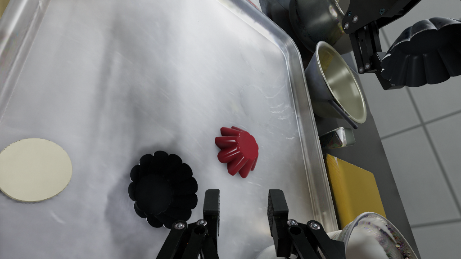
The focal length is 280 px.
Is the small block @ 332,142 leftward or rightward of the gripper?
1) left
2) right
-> 2
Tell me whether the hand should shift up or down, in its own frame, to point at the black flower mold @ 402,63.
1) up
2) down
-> 1
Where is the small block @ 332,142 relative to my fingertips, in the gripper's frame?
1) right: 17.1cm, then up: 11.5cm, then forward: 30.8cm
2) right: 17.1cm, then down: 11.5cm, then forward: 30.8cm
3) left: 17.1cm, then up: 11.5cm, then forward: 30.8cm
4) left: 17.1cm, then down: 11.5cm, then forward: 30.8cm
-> 2
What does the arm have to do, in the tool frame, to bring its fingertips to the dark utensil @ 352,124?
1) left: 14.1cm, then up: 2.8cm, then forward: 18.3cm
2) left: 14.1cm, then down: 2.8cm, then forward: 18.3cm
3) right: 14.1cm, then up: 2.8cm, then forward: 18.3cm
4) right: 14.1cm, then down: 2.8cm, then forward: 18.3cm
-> 4
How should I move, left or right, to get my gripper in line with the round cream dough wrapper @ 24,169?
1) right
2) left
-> 2
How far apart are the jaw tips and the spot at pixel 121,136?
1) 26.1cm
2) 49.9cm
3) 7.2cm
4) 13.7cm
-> 4
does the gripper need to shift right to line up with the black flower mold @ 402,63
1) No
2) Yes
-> 2
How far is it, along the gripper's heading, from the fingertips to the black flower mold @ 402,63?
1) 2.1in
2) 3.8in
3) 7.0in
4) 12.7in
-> 2
